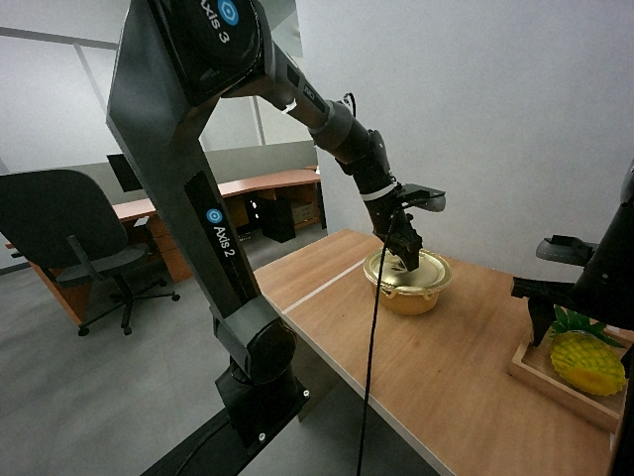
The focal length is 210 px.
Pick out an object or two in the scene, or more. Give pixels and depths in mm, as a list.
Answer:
- pot (405, 304): 400 mm
- yellow pineapple (578, 356): 250 mm

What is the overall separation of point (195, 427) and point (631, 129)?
60.63 inches

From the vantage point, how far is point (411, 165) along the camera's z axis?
576 mm

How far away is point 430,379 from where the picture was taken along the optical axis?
0.999 feet

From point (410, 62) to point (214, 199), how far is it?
58.2cm

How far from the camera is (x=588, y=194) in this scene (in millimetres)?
367

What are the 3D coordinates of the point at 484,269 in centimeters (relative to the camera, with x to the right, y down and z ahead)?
(41.4, 7.7, 52.0)

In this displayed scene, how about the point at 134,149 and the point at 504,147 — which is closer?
the point at 134,149

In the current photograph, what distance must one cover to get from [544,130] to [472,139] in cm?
10.9

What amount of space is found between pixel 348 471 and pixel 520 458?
2.630ft

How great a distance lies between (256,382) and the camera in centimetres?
21.6

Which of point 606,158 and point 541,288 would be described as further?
point 606,158

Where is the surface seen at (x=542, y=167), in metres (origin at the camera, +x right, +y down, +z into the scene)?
(0.423, -0.133, 0.396)

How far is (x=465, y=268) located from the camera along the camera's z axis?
533mm

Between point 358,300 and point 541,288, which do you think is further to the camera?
point 358,300

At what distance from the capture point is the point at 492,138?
1.421 feet

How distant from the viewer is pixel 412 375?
1.025 feet

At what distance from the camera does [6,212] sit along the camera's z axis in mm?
1077
